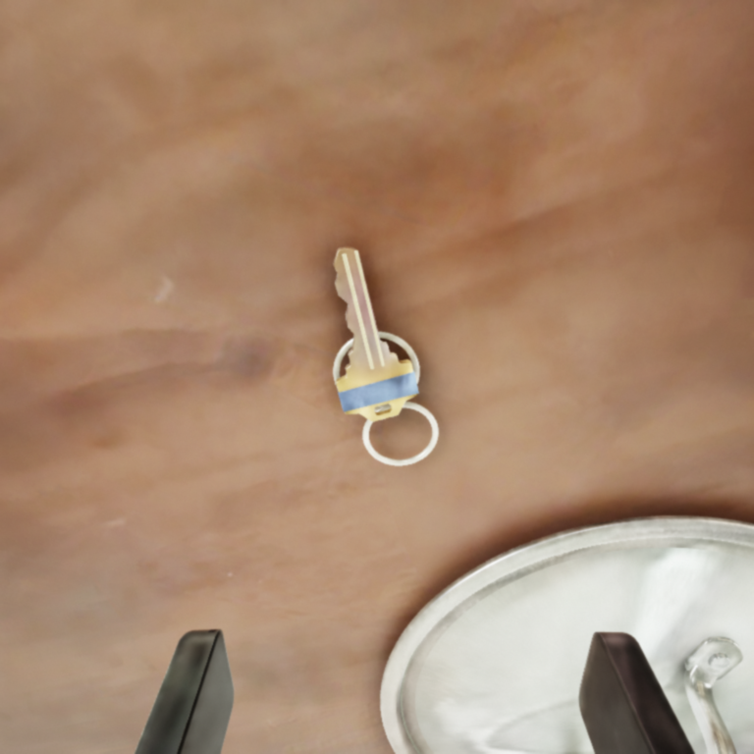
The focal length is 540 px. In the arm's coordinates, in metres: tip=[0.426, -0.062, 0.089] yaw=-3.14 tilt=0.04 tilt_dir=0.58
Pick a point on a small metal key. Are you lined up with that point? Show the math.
Small metal key: at (370, 385)
Spot straight below the gripper: (400, 439)
Error right in the image: about -0.009 m
Error up in the image: about 0.023 m
Image right, in the arm's axes = (cos(yaw), sin(yaw)) = (cos(-3.14), sin(-3.14)) = (-1.000, -0.002)
Image up, in the arm's axes = (-sin(yaw), cos(yaw)) = (0.002, -1.000)
Move = error right * image right + error up * image up = -0.009 * (-1.000, -0.002) + 0.023 * (0.002, -1.000) = (0.009, -0.023) m
Goal = tip + move = (0.426, -0.062) + (0.009, -0.023) = (0.435, -0.085) m
Distance to move = sqrt(0.009^2 + (-0.023)^2) = 0.025 m
Lined up (within 0.02 m)? 0.025 >= 0.02, so no
